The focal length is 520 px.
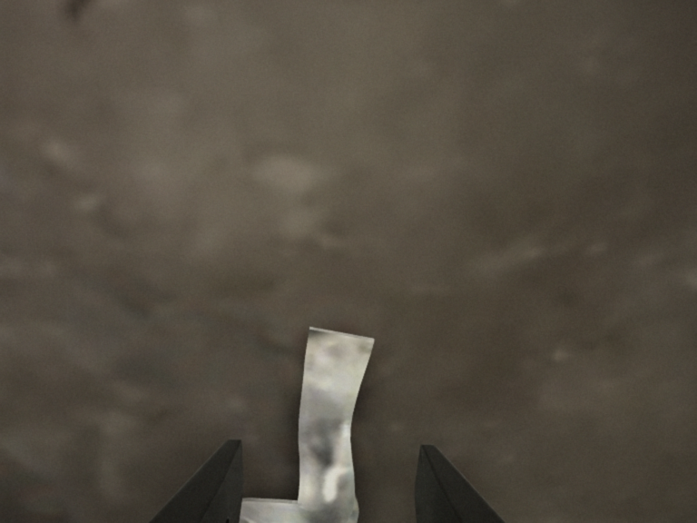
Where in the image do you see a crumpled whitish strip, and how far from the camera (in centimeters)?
[334,473], 11.5 centimeters

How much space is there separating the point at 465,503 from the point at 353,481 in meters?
0.039

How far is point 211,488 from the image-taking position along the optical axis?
8.4 centimetres

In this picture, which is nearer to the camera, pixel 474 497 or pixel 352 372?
pixel 474 497

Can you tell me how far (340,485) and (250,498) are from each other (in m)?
0.021

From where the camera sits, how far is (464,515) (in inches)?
3.11

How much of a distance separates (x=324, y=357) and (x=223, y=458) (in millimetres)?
27

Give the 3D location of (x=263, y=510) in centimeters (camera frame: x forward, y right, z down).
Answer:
(11.8, -1.9, 5.6)

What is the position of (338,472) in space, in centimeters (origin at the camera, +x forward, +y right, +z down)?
(11.5, -0.2, 4.7)

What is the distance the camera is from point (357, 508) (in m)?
0.124

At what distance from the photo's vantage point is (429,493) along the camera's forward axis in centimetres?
9.7

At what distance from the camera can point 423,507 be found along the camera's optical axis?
10.2 centimetres

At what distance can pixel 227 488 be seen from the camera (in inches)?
3.60

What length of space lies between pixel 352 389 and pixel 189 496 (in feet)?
0.128

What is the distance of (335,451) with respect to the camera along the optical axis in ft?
0.374

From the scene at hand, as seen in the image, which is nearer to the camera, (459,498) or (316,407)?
(459,498)

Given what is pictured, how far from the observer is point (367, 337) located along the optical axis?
109 millimetres

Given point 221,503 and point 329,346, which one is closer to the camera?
point 221,503
